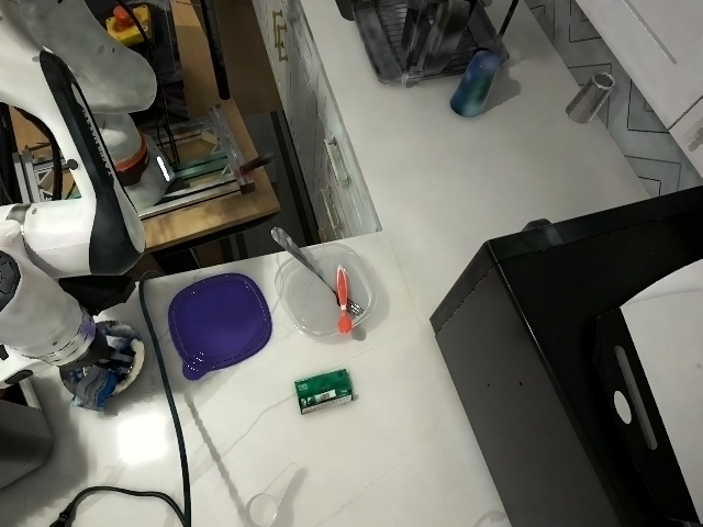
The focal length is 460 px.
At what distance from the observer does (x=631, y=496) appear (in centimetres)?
46.8

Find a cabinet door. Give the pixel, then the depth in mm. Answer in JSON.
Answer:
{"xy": [297, 83], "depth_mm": 1644}

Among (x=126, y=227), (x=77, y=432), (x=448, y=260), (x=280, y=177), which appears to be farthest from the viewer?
(x=280, y=177)

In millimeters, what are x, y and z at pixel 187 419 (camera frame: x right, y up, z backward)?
(-272, -259, -763)

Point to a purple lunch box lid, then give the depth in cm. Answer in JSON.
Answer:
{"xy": [215, 322], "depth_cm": 83.7}

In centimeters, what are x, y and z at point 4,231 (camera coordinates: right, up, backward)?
(-38.3, 3.6, -51.0)

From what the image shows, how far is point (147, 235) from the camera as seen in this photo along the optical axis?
110.8cm

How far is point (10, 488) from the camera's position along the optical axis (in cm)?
69.7

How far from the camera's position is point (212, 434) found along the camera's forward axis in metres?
0.757

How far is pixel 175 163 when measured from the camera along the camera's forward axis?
3.679 feet

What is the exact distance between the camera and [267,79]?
2.336 m

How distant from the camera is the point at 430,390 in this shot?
82.4 centimetres

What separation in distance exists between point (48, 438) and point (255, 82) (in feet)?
6.532

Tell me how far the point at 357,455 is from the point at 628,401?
17.01 inches

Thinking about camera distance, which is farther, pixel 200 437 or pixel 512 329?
pixel 200 437

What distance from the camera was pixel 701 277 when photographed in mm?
578

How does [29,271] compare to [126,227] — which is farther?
[126,227]

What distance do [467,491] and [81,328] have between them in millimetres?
632

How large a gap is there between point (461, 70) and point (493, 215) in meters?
0.414
